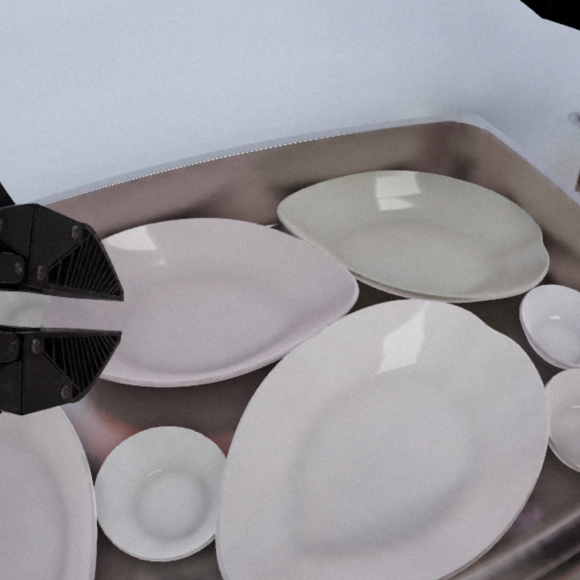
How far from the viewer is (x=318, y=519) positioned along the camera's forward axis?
0.218 m

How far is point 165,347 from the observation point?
295mm

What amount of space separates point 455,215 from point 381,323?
0.151 m

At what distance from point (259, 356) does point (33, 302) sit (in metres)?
0.181

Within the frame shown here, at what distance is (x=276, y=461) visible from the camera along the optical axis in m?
0.232

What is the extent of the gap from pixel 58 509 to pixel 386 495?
17.3 centimetres

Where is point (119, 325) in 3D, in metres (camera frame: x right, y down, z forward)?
(-0.114, 0.023, 0.309)

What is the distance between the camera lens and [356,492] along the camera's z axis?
8.94 inches

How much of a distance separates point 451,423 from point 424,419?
0.052 ft

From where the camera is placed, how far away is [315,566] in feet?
0.637

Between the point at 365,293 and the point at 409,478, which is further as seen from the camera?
the point at 365,293

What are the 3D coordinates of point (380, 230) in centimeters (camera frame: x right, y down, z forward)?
(7.1, -4.7, 37.4)

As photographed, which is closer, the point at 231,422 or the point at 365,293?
the point at 231,422

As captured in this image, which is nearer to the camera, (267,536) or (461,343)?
(267,536)

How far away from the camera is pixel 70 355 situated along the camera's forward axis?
14.9cm

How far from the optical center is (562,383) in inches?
9.98

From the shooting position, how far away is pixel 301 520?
217mm
